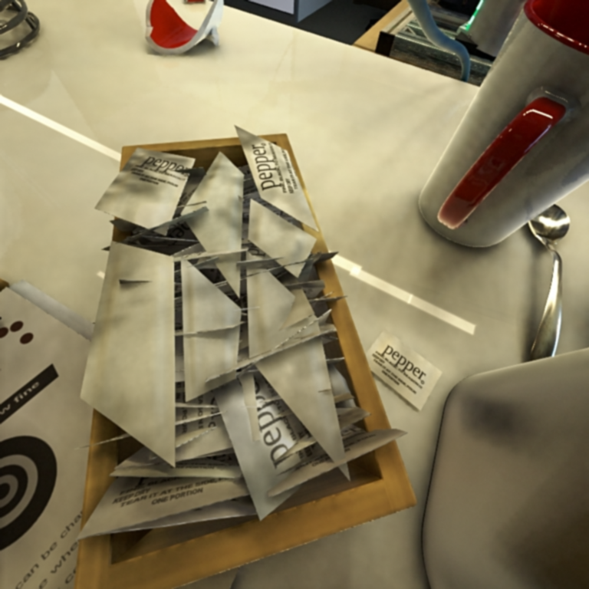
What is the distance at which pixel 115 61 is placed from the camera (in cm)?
29.0

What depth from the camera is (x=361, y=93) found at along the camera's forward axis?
0.292 metres

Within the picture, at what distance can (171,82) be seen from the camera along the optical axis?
0.910 feet

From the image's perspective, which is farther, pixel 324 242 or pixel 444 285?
pixel 444 285

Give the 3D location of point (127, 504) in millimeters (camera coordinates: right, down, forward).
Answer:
(-39, 50, 59)

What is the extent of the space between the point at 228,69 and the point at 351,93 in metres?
0.149

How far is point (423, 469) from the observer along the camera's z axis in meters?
0.128

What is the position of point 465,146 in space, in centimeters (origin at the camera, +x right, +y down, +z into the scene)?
(10.6, -9.2, 15.6)

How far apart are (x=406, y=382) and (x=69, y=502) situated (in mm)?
173

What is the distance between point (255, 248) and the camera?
0.098 m

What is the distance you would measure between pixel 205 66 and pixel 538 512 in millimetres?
442

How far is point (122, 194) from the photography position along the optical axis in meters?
0.100

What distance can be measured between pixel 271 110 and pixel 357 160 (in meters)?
0.112

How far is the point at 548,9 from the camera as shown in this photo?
5.27 inches

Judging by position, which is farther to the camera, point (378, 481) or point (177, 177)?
point (177, 177)

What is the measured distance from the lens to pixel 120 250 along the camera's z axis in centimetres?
8.9

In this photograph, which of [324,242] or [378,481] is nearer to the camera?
[378,481]
